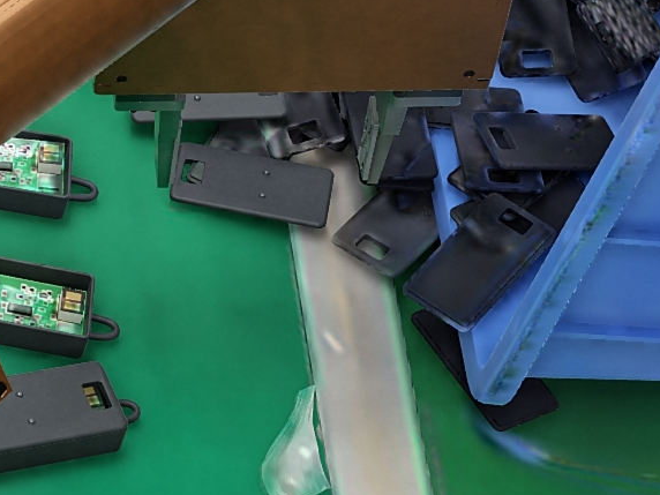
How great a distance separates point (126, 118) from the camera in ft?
5.38

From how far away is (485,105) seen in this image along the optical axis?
1653 mm

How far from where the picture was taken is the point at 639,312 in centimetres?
154.2

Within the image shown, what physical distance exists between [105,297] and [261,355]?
2.71 inches

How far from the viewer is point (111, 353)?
155.4cm

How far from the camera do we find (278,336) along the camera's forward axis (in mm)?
1583

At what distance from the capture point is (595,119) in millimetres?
1664

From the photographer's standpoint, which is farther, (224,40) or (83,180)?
(83,180)

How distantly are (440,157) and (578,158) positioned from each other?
60 millimetres

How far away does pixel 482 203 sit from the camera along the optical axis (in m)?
1.61

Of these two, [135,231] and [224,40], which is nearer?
[224,40]

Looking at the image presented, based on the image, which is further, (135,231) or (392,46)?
(135,231)

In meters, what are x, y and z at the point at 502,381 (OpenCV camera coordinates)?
(0.070, 0.054, 1.543)

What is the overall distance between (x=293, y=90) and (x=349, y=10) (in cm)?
5.1

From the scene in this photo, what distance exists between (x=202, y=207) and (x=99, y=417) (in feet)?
0.47

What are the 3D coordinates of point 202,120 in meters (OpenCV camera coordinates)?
(-0.055, -0.054, 1.632)

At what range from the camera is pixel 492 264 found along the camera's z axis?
5.219 ft
